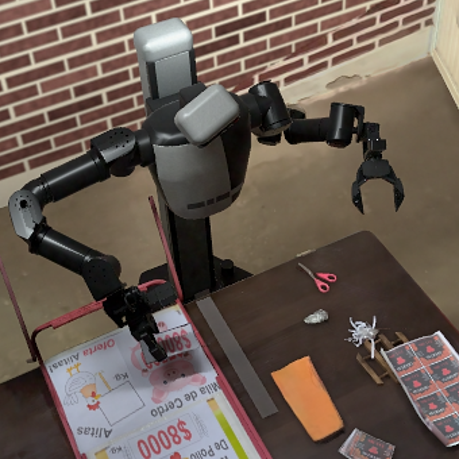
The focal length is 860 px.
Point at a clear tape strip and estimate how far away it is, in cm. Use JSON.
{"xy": [257, 393], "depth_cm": 235.6}
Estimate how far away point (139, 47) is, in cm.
239.7
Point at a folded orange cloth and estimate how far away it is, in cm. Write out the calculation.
Pixel: (315, 396)
Edge pixels: (289, 364), (328, 438)
Apparent size = √((328 - 289)² + (438 - 364)²) = 84 px
Actual size ≈ 23.2 cm
Depth = focal length · actual size / apparent size = 860 · 23.2 / 84 = 237.5 cm
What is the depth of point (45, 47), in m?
3.64
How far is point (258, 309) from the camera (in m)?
2.57
